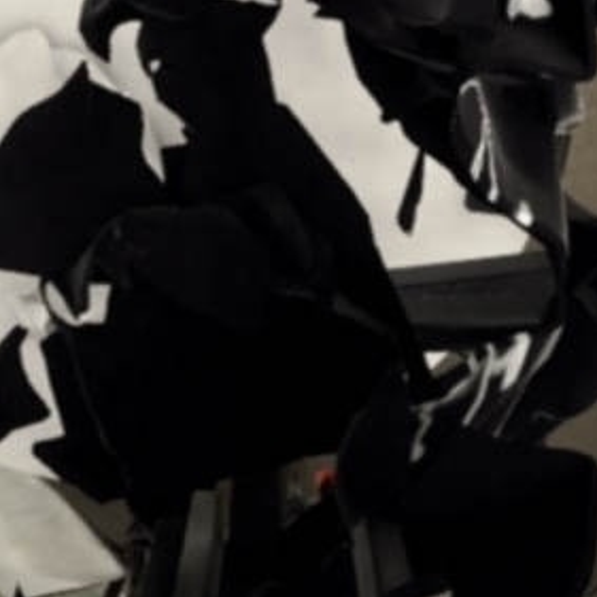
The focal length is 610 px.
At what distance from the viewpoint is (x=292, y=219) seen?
0.618 ft

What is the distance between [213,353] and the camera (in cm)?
22.0

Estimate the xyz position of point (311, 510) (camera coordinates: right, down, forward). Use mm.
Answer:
(6, 98, 272)

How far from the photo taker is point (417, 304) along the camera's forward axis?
0.282 meters

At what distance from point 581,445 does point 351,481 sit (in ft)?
5.681

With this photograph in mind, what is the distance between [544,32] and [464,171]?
9.0 cm

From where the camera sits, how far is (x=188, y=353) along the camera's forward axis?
8.73 inches

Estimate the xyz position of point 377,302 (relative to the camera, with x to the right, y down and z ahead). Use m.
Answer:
(0.027, 0.002, 0.216)

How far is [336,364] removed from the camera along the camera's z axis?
23.6cm

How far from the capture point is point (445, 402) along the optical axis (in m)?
0.119

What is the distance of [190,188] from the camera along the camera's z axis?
0.200 m

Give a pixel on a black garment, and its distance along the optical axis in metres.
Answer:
[245,383], 0.223 metres

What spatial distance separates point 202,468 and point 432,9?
0.592 feet

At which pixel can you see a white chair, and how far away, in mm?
(35, 534), 1112 mm

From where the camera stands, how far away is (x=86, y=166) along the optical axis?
194mm

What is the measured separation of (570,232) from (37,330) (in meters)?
0.506
